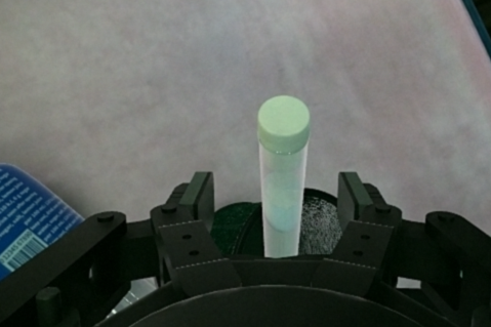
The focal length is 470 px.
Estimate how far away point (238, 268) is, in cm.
11.8
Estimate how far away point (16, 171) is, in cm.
25.4
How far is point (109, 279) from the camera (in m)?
0.143
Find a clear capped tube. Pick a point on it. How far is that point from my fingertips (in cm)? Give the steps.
Where the fingertips would meet: at (275, 197), depth ≈ 19.3 cm
Clear capped tube: at (289, 188), depth ≈ 20.4 cm
Forward = object depth − fingertip depth = 20.4 − 19.3 = 1.1 cm
Right of the fingertips ≈ 0.6 cm
Down from the fingertips ≈ -0.2 cm
Distance = √(forward² + right² + down²) = √(1.1² + 0.6² + (-0.2)²) = 1.3 cm
